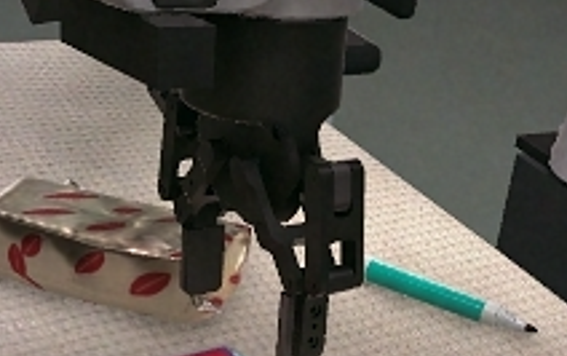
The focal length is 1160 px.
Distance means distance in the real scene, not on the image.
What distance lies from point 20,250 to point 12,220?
0.018m

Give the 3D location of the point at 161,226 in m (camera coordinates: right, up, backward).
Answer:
(-0.073, -0.030, -0.717)

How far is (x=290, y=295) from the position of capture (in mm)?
534

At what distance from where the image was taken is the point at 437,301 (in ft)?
2.413

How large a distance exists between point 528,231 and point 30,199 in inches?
17.84

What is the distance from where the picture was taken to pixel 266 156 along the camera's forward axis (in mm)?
534

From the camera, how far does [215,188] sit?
1.891 ft

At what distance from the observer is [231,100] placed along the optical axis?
0.517 m

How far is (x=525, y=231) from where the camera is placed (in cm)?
100.3

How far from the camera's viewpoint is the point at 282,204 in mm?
538

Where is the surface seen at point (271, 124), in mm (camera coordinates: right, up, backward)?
(-5, 24, -527)

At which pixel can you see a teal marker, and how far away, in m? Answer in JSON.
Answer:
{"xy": [466, 309], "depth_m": 0.726}

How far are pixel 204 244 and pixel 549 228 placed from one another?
17.65 inches

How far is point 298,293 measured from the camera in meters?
0.528
